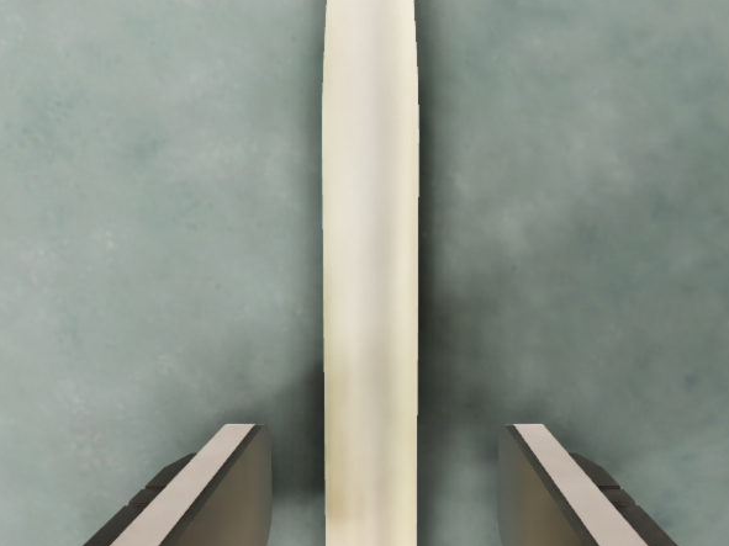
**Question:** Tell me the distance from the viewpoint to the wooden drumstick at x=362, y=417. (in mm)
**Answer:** approx. 73 millimeters

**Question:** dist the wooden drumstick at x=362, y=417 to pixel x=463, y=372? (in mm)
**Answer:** approx. 25 millimeters

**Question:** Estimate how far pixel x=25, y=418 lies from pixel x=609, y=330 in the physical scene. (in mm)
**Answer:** approx. 114 millimeters

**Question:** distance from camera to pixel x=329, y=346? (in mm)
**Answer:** approx. 76 millimeters

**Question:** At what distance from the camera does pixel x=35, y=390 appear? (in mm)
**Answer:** approx. 93 millimeters

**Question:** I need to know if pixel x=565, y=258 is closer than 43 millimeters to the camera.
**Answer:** nope

